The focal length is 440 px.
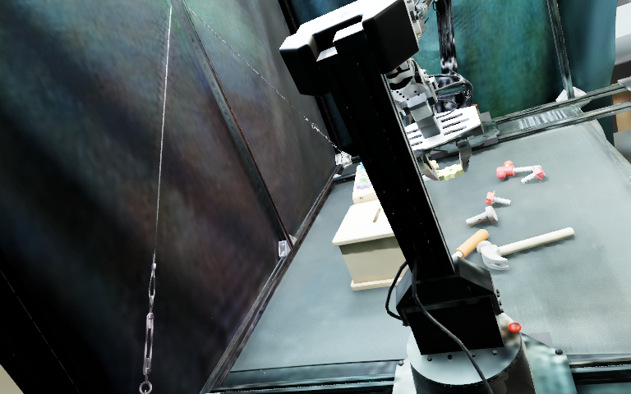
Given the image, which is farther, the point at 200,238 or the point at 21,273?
the point at 200,238

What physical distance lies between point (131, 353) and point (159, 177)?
276 mm

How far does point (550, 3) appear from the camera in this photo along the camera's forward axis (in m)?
1.215

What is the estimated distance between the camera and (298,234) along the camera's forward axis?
1.161m

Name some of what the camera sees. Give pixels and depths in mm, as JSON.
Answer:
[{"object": "grey bolt", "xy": [488, 214], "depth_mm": 869}, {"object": "hammer", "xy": [489, 253], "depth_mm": 756}, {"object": "yellow gear", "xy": [452, 171], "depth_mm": 798}]

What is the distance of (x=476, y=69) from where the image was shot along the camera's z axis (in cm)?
139.8

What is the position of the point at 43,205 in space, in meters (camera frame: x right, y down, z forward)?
(-0.343, 0.011, 0.554)

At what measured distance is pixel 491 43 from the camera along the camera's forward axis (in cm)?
133.4

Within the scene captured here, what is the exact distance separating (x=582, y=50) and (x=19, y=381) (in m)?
1.509

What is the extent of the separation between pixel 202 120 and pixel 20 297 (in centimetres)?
51.0

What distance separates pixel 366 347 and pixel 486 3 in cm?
108.7

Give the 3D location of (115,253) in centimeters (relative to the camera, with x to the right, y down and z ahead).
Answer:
(-29.0, 8.2, 63.7)

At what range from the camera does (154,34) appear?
0.827 m

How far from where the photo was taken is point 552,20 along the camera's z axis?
1.232 m

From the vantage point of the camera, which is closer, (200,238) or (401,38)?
(401,38)

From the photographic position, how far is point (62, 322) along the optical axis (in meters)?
0.543

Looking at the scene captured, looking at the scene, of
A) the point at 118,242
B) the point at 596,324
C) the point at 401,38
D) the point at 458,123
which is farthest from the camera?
the point at 458,123

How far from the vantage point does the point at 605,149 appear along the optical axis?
3.232 ft
